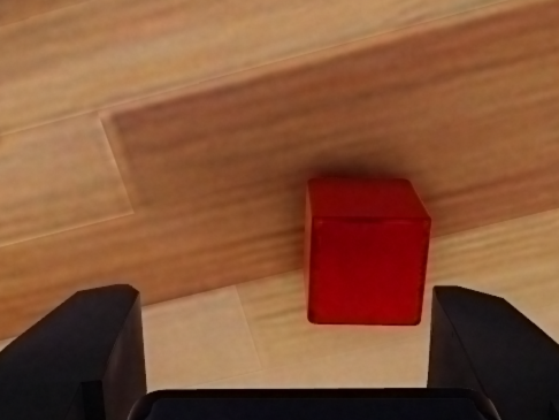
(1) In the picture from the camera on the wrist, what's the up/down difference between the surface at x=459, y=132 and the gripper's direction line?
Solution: 1.8 centimeters up
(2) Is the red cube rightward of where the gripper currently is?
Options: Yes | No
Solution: Yes
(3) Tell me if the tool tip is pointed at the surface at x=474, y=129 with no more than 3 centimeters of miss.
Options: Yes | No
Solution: No
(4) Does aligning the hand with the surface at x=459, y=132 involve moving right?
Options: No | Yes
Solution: Yes
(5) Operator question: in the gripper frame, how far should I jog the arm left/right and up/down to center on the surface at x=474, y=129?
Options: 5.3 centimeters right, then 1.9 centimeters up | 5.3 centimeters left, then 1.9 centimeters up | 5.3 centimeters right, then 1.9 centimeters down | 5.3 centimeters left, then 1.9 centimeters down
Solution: 5.3 centimeters right, then 1.9 centimeters up
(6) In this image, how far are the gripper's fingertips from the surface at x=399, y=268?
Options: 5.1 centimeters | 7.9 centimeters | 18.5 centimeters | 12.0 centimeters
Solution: 5.1 centimeters
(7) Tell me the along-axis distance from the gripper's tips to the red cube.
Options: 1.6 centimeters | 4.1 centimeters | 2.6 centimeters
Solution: 4.1 centimeters
